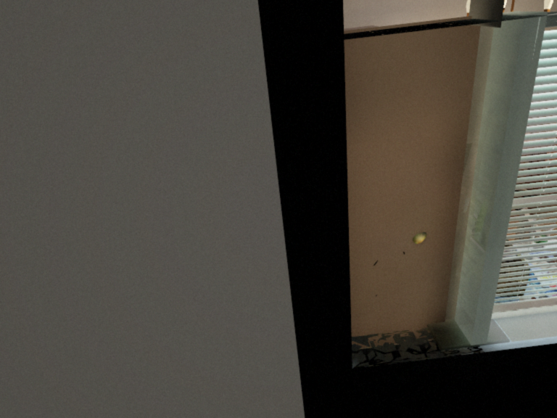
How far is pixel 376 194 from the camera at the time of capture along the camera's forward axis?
1036mm

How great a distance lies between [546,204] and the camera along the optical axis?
1077 mm

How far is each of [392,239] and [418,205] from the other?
117 millimetres

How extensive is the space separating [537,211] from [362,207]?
0.489m

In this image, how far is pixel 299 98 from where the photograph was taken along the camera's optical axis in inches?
30.67

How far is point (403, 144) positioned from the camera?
97.7 centimetres

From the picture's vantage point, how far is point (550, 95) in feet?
3.063

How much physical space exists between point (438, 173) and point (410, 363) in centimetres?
68.2

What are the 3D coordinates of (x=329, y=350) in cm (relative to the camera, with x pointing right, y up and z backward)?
(14.1, -39.1, -109.5)

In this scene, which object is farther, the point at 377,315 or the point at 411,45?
the point at 377,315

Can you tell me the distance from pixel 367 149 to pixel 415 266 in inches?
15.80

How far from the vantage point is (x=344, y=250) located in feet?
3.108

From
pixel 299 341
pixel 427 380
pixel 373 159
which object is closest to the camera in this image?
pixel 373 159

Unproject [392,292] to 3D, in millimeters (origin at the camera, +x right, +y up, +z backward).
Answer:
(341, -251, -1191)

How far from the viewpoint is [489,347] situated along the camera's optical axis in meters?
1.165

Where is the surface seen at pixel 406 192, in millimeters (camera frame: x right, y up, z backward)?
(335, 43, -1039)

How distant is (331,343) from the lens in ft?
3.552

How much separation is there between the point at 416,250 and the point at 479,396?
715mm

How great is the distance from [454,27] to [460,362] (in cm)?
105.6

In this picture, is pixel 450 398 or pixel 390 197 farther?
pixel 450 398

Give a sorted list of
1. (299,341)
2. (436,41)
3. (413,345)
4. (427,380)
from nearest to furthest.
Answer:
(436,41)
(299,341)
(413,345)
(427,380)

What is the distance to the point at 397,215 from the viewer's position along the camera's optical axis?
106.9 centimetres

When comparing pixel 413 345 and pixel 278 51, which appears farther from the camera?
pixel 413 345
